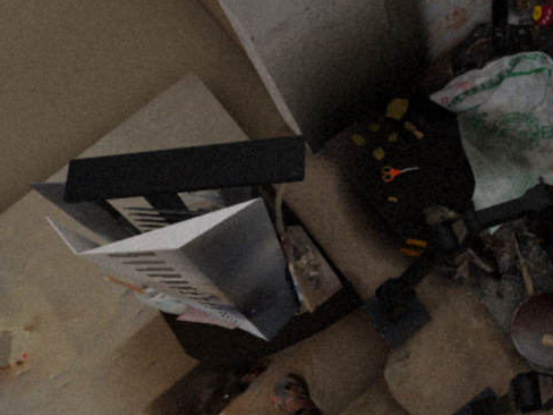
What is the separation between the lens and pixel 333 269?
2.28 m

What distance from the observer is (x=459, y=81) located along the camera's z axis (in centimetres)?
213.6

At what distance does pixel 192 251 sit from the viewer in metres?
1.50

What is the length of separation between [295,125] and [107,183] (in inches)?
32.44

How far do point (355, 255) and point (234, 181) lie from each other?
79.1 cm

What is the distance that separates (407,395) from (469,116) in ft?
2.77

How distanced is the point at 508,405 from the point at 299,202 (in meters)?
1.02

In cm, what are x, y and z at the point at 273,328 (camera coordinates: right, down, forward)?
(-0.9, 36.1, 214.4)

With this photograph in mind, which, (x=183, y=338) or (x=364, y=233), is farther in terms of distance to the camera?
(x=183, y=338)

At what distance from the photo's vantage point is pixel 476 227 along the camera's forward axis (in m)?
1.62

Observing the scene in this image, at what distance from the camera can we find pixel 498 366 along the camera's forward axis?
1.87 metres

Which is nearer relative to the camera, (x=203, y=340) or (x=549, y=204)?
(x=549, y=204)

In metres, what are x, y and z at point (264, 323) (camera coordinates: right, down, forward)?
(-0.034, 0.336, 2.072)

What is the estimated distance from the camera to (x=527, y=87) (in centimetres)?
207.2

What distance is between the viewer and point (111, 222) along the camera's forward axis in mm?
1748

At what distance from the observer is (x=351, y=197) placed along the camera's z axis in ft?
7.38

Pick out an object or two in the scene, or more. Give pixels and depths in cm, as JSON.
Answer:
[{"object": "maroon round disc", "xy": [527, 323], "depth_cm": 184.0}]
